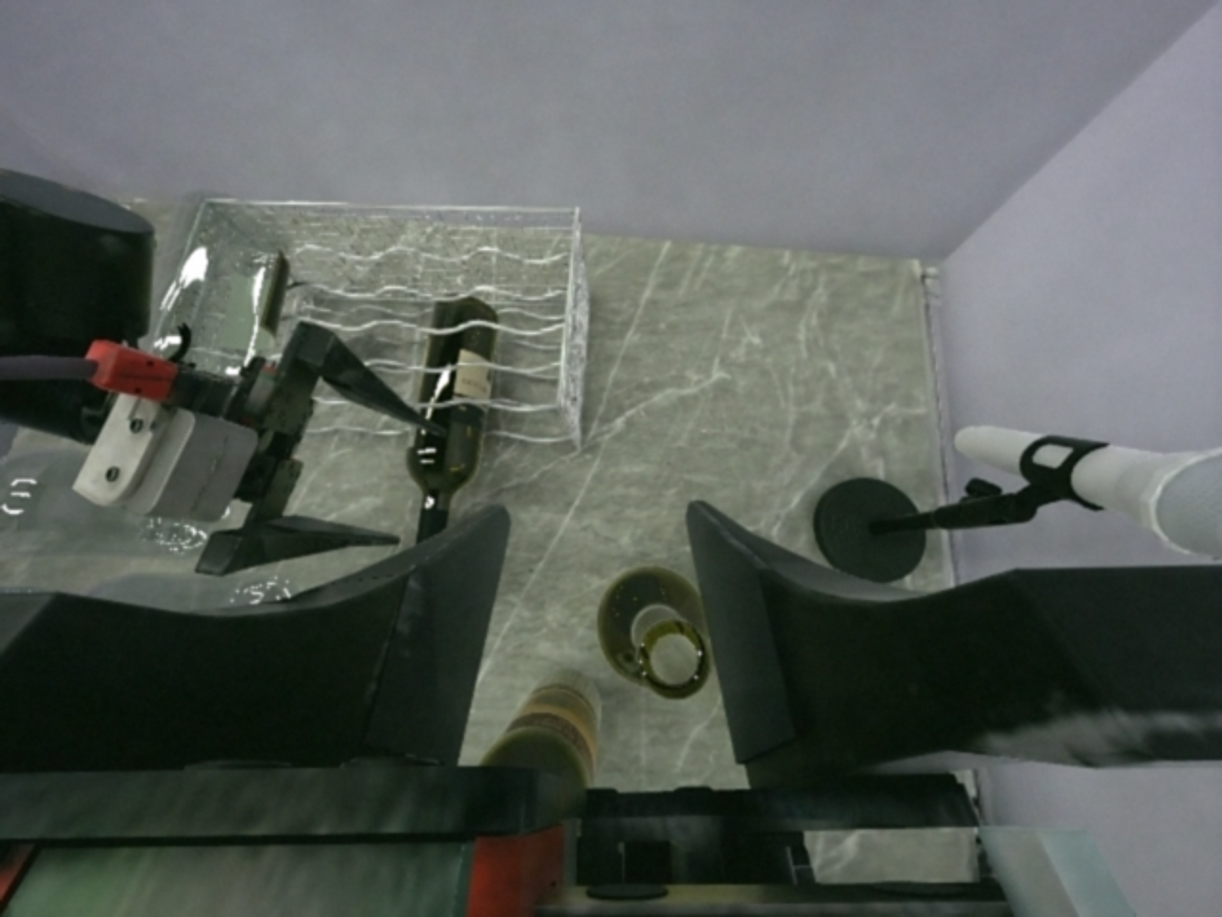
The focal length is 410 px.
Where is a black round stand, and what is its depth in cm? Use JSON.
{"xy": [852, 537], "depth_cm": 44.1}
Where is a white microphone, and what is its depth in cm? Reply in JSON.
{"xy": [1165, 509], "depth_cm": 18.4}
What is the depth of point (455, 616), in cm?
10.5
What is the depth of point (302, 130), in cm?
48.9
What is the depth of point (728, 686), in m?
0.108
